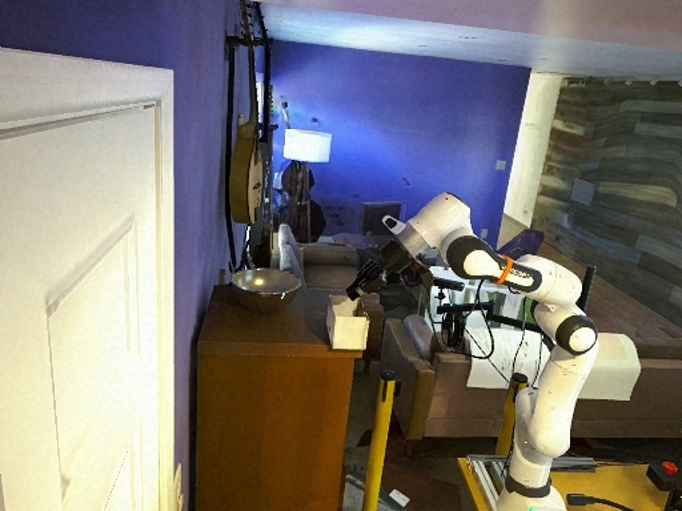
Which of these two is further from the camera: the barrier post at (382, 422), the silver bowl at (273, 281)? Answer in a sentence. That's the barrier post.
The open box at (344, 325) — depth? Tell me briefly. Somewhere near 128cm.
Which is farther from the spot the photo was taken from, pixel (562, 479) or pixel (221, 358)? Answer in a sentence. The farther one is pixel (562, 479).
